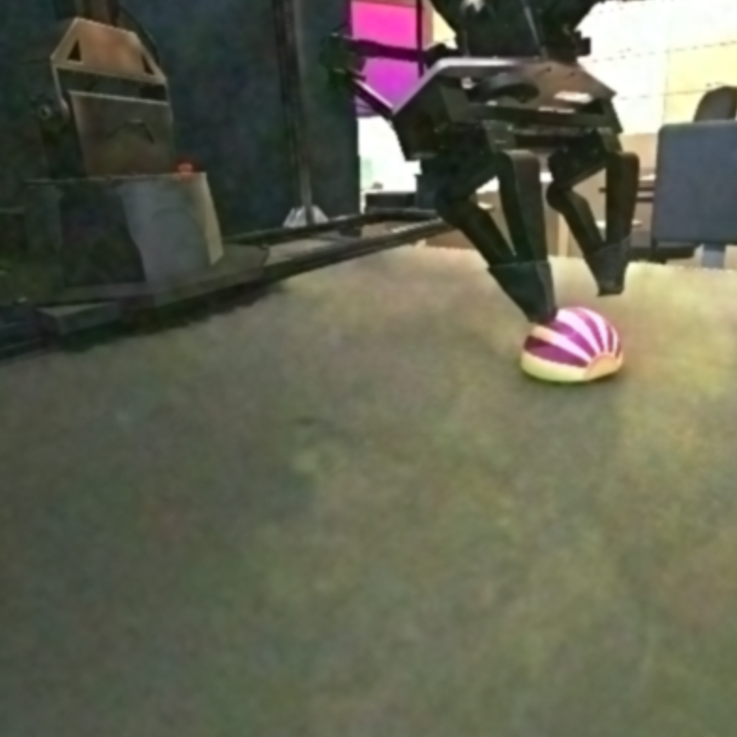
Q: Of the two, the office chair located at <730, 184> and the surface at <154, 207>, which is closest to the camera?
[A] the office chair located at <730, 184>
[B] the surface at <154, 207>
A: [B] the surface at <154, 207>
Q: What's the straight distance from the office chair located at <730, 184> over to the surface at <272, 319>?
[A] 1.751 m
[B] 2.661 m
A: [A] 1.751 m
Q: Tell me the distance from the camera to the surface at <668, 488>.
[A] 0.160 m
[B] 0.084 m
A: [A] 0.160 m
